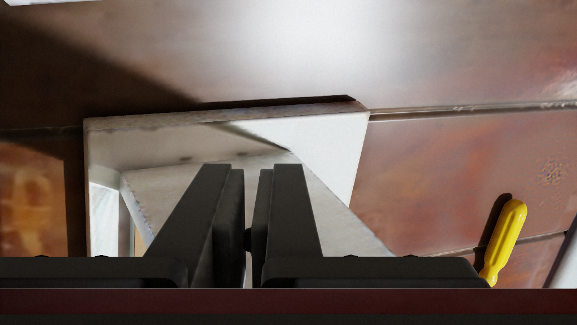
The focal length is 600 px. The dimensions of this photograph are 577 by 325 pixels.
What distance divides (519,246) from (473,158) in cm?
13.4

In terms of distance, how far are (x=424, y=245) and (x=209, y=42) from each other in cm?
25.1

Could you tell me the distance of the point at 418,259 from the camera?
0.253 feet

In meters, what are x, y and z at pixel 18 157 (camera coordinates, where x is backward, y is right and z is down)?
(-0.294, -0.133, -0.002)

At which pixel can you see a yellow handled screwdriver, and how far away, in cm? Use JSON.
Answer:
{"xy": [508, 221], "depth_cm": 47.3}

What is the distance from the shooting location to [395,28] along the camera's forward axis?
1.149 feet

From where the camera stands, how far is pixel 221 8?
0.30m

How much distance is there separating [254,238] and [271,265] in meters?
0.03

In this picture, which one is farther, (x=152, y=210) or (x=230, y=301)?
(x=152, y=210)

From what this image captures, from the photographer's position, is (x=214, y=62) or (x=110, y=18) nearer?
(x=110, y=18)

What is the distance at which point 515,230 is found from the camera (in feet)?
1.56

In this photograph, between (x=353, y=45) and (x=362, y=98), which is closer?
(x=353, y=45)

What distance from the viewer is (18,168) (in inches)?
11.67

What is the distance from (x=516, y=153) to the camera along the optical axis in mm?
457

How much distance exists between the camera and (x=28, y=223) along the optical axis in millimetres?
314

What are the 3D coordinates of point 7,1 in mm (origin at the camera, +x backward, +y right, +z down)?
(-254, -119, -68)

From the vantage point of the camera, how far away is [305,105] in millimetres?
346

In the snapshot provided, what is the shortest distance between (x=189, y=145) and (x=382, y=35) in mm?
131
